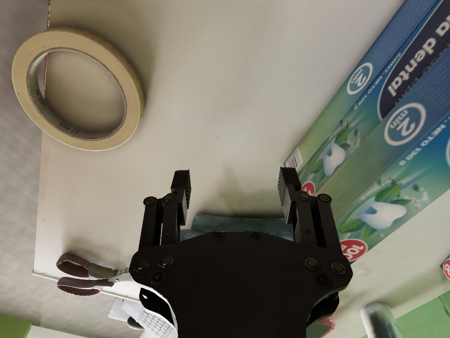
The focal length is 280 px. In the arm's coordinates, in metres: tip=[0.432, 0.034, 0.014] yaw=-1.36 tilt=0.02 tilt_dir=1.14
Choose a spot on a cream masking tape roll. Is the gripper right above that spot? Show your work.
Cream masking tape roll: at (28, 67)
Going straight down, the gripper lands at: (233, 111)
Gap right in the image ≈ -0.160 m
Gap up in the image ≈ 0.049 m
Image right, in the arm's axes = (cos(yaw), sin(yaw)) = (cos(-1.36), sin(-1.36)) = (0.209, -0.978)
Image up, in the arm's axes = (-sin(yaw), cos(yaw)) = (0.978, 0.209)
Move = gap right · image right + gap up · image up = -0.160 · (0.209, -0.978) + 0.049 · (0.978, 0.209) = (0.014, 0.167) m
Target = tip + move = (0.432, 0.034) + (0.014, 0.167) = (0.446, 0.201) m
Length of the move = √(0.014² + 0.167²) = 0.168 m
Lined up (within 0.02 m)? 0.168 ≥ 0.02, so no
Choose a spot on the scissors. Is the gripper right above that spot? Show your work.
Scissors: at (93, 276)
Going straight down, the gripper lands at: (233, 111)
Gap right in the image ≈ -0.195 m
Gap up in the image ≈ -0.233 m
Image right, in the arm's axes = (cos(yaw), sin(yaw)) = (cos(-1.36), sin(-1.36)) = (0.209, -0.978)
Image up, in the arm's axes = (-sin(yaw), cos(yaw)) = (0.978, 0.209)
Move = gap right · image right + gap up · image up = -0.195 · (0.209, -0.978) + (-0.233) · (0.978, 0.209) = (-0.269, 0.142) m
Target = tip + move = (0.432, 0.034) + (-0.269, 0.142) = (0.163, 0.176) m
Length of the move = √((-0.269)² + 0.142²) = 0.304 m
Lined up (within 0.02 m)? 0.304 ≥ 0.02, so no
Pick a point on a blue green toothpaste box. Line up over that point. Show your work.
Blue green toothpaste box: at (389, 34)
Going straight down, the gripper lands at: (233, 111)
Gap right in the image ≈ 0.107 m
Gap up in the image ≈ 0.061 m
Image right, in the arm's axes = (cos(yaw), sin(yaw)) = (cos(-1.36), sin(-1.36)) = (0.209, -0.978)
Image up, in the arm's axes = (-sin(yaw), cos(yaw)) = (0.978, 0.209)
Move = gap right · image right + gap up · image up = 0.107 · (0.209, -0.978) + 0.061 · (0.978, 0.209) = (0.082, -0.092) m
Target = tip + move = (0.432, 0.034) + (0.082, -0.092) = (0.514, -0.058) m
Length of the move = √(0.082² + (-0.092)²) = 0.123 m
Lined up before moving (within 0.02 m)? 0.123 ≥ 0.02, so no
